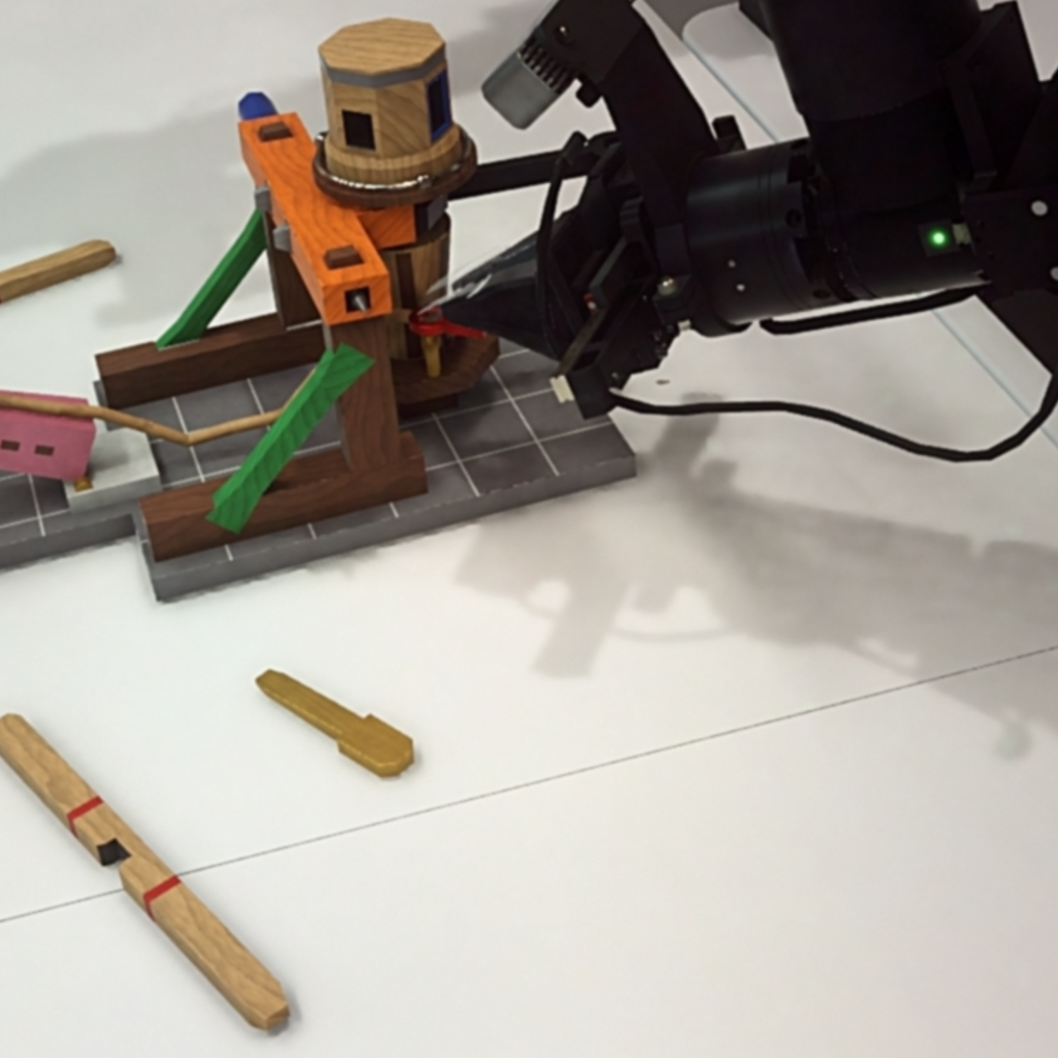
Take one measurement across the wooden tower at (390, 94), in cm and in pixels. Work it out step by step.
Real size ≈ 6.4 cm
Edge pixels: (389, 17), (393, 184)
Size in the image = √((393 − 389)² + (184 − 17)²) = 167 px
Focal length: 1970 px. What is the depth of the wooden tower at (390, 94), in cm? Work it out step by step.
Distance = focal length × real size / size in the image = 1970 × 6.4 / 167 = 75.5 cm
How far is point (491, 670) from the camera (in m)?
0.685
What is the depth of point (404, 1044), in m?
0.561
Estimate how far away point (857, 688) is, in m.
0.661
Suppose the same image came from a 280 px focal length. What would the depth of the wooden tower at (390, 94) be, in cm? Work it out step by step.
Distance = focal length × real size / size in the image = 280 × 6.4 / 167 = 10.7 cm
